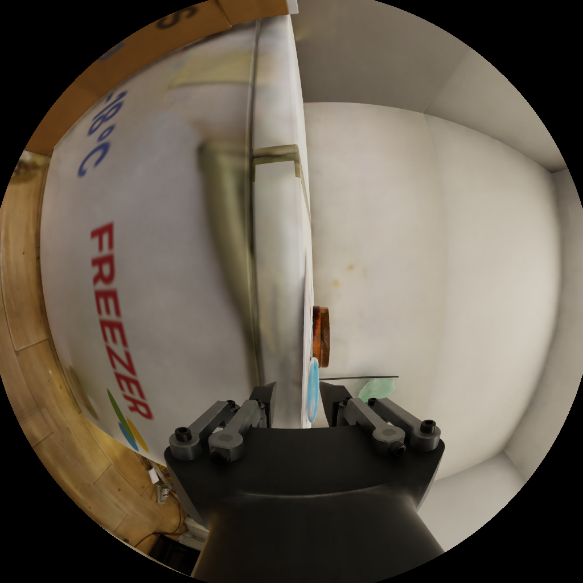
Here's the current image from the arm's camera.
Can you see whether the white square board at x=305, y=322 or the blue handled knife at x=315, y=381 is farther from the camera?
The blue handled knife, by depth.

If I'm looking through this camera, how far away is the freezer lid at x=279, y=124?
18.2 cm from the camera.

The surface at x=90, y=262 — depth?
The surface at x=90, y=262 sits about 24.3 cm away.

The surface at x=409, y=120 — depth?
62.2 cm or so.

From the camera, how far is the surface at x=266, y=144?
18.9 cm from the camera.

